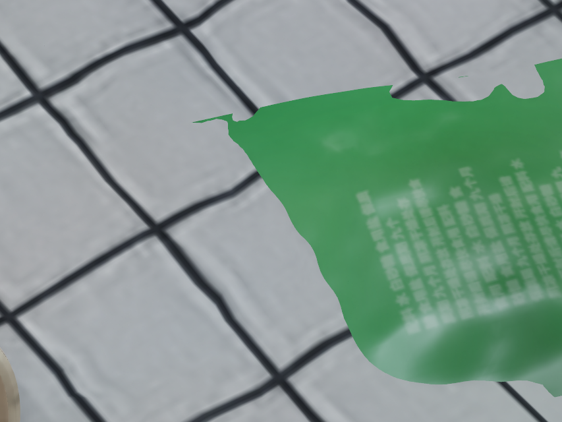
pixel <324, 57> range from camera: 60.5cm
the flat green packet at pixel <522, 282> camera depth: 56.3cm
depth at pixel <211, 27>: 61.1cm
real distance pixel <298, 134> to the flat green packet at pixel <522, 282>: 6.4cm
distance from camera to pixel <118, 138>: 59.1cm
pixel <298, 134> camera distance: 59.1cm
